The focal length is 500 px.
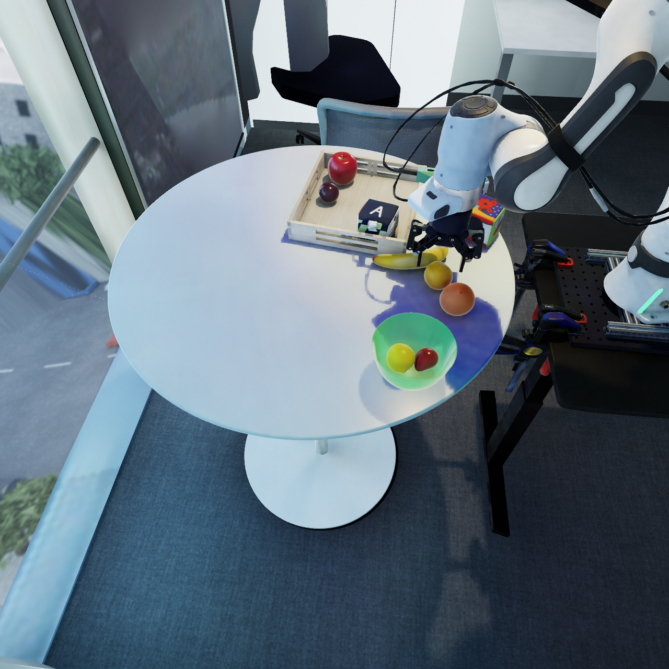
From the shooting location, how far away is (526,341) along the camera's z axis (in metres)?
1.18

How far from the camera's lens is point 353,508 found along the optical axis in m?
1.84

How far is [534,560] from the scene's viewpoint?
5.731 ft

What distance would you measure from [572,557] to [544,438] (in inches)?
17.94

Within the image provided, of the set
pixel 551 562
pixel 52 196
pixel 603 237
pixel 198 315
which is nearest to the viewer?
pixel 198 315

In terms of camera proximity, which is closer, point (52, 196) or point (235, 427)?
point (235, 427)

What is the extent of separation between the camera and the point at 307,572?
1724mm

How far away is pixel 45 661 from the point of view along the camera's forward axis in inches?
61.76

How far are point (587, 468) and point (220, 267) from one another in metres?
1.63

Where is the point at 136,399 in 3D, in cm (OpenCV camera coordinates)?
(-84.3, 27.4, 212.9)

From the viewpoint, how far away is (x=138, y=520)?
6.012 feet

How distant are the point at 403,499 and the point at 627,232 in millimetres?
1169

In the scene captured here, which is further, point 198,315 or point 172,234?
point 172,234

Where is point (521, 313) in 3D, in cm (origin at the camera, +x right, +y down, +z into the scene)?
(90.7, -10.3, 243.0)

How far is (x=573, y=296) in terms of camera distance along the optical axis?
1155mm

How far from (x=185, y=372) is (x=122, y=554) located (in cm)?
115.9

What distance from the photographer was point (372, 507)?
6.060ft
